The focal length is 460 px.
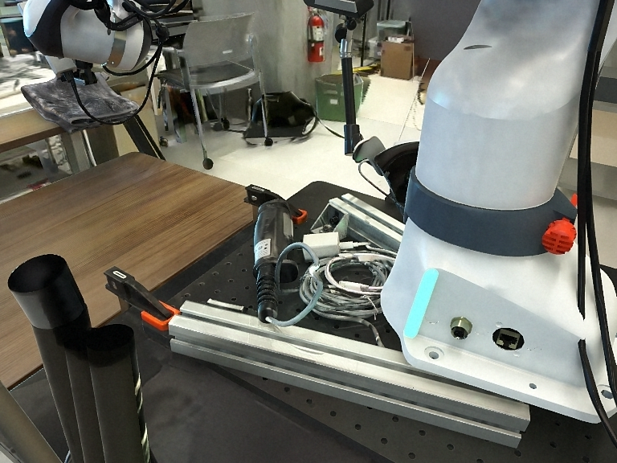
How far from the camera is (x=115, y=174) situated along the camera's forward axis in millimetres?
1023

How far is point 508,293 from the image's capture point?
354 millimetres

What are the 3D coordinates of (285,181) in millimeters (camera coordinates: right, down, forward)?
(-129, -282, 2604)

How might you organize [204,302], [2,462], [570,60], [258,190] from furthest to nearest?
1. [2,462]
2. [258,190]
3. [204,302]
4. [570,60]

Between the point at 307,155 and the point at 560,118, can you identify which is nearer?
the point at 560,118

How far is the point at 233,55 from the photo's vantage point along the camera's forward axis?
265.1cm

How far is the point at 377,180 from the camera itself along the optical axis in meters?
2.632

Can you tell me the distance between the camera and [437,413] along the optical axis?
402mm

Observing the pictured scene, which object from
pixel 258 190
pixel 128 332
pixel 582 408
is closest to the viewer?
pixel 128 332

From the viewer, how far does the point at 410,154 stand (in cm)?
67.5

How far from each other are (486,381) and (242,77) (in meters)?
2.538

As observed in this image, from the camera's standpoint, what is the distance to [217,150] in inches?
116.44

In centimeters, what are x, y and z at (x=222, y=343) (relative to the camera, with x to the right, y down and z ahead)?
(-8.3, 10.7, 44.4)

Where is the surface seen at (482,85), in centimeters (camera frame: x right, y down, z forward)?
(11.7, -9.8, 31.2)

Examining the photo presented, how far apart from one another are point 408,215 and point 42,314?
27.9cm

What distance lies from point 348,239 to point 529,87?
38.8 cm

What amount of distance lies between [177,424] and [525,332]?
311mm

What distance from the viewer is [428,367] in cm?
38.8

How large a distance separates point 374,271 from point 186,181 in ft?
1.847

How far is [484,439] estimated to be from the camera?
15.65 inches

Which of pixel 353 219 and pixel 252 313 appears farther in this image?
pixel 353 219

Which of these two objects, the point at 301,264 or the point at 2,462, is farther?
the point at 2,462

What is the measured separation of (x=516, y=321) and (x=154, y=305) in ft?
1.184
